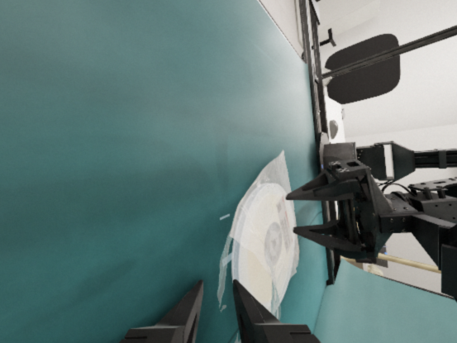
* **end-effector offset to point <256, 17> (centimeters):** 6 right / 38 up / 10 forward
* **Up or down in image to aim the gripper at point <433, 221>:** up
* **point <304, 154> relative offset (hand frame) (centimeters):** 23 right / 16 up / 28 forward
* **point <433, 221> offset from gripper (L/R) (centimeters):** 23 right
